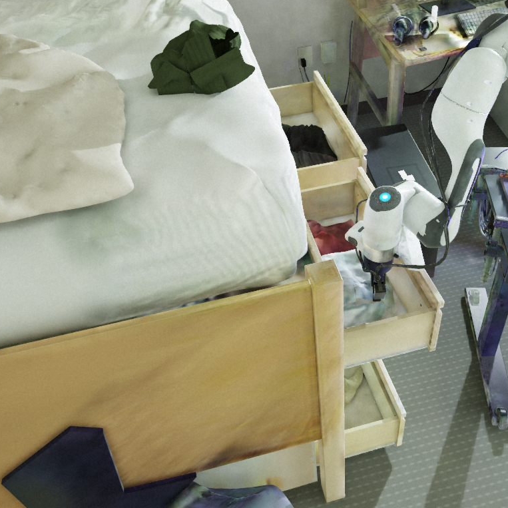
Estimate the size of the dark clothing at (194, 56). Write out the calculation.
True size ≈ 20.7 cm
Edges: (153, 57), (242, 56)
Apparent size = √((242 - 153)² + (57 - 56)²) = 89 px
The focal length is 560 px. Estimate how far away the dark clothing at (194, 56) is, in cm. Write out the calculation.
Depth = focal length · true size / apparent size = 560 · 20.7 / 89 = 130.2 cm
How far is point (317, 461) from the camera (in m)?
1.800
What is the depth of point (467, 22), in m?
2.498
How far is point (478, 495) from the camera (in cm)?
177.7
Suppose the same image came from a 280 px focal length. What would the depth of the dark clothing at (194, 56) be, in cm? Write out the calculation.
Depth = focal length · true size / apparent size = 280 · 20.7 / 89 = 65.1 cm
